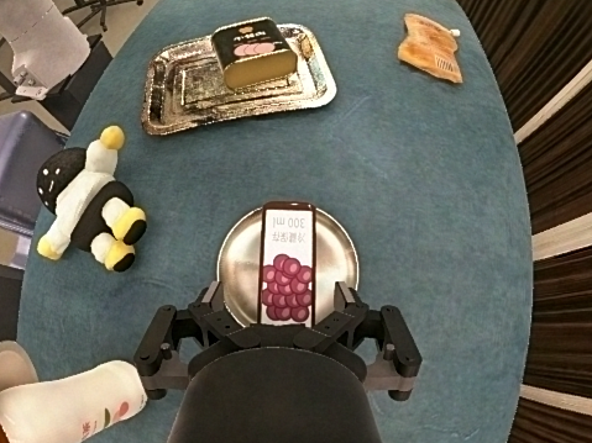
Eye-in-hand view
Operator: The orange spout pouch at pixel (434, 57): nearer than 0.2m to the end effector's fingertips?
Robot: no
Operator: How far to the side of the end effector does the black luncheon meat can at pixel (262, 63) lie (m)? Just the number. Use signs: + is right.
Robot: -0.022
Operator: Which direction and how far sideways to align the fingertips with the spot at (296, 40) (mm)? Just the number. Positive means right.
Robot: +25
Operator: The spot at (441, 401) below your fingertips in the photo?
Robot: yes
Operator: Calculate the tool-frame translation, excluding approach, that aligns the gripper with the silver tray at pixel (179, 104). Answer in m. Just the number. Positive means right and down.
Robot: -0.137, -0.184
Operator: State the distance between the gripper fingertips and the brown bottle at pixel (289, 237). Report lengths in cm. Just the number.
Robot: 4.7
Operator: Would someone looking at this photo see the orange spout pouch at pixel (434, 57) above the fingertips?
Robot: yes
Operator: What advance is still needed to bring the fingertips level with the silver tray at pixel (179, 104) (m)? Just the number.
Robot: 0.174
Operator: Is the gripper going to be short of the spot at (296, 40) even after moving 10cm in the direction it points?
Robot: yes
